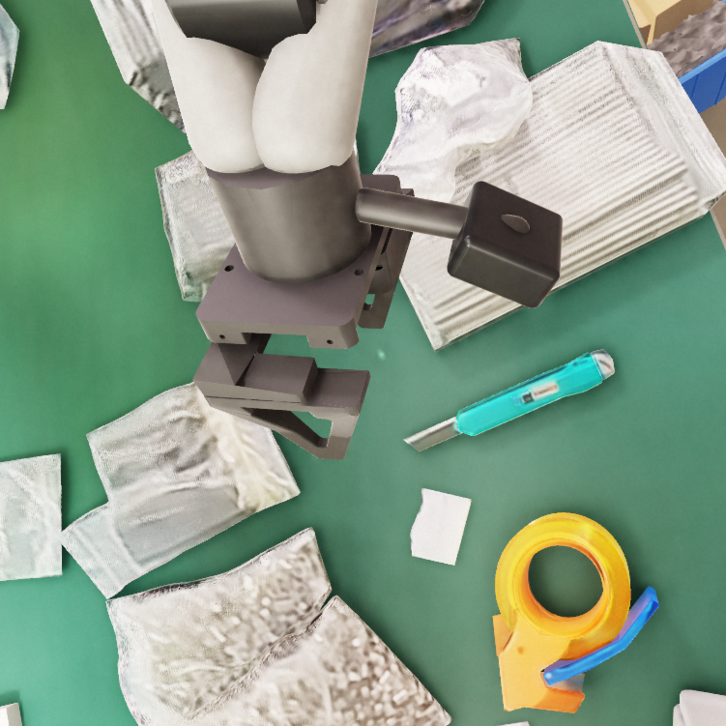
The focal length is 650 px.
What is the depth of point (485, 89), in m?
0.54
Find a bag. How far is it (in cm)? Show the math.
Position in the image: (455, 106)
Edge pixels: (400, 79), (509, 141)
Span in pixels = sqrt((509 - 400)^2 + (141 - 79)^2) = 125 px
Real span: about 11.4 cm
Distance from the camera = focal length * real span / span in pixels = 650 * 11.4 / 125 = 59.3 cm
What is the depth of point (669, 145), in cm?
55.6
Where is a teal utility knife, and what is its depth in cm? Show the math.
Position in the image: (498, 412)
Edge pixels: (415, 448), (596, 367)
Span in pixels = sqrt((596 - 415)^2 + (448 - 367)^2) = 198 px
Real span: about 17.8 cm
Distance from the camera = focal length * real span / span in pixels = 650 * 17.8 / 198 = 58.4 cm
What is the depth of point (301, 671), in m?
0.54
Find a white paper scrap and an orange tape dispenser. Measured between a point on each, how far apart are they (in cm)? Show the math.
White paper scrap: at (450, 515), depth: about 57.9 cm
Orange tape dispenser: at (586, 646), depth: about 49.8 cm
Difference in the image plane: about 13.2 cm
Depth difference = 57.9 - 49.8 = 8.1 cm
Distance = sqrt(difference in the image plane^2 + depth difference^2) = sqrt(13.2^2 + 8.1^2) = 15.5 cm
